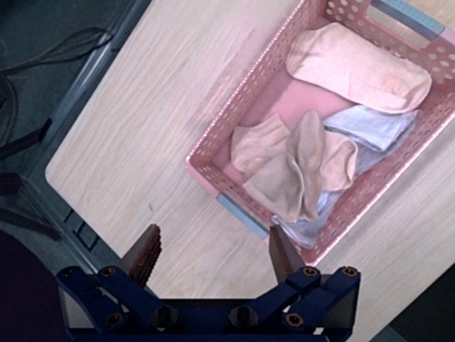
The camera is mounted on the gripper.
If I drew a straight line from the pinkish-beige sock seen at (260, 174) to the pale blue sock seen at (360, 122), how long would it be? Measure in centimetres.
Answer: About 15.0 cm.
What's the real length of the pale pink sock seen at (331, 67), longest dimension? Measure in centimetres.
Answer: About 18.0 cm.
Camera-to-pale pink sock seen at (331, 67) range? Measure in centimetres.
Answer: About 36.7 cm.
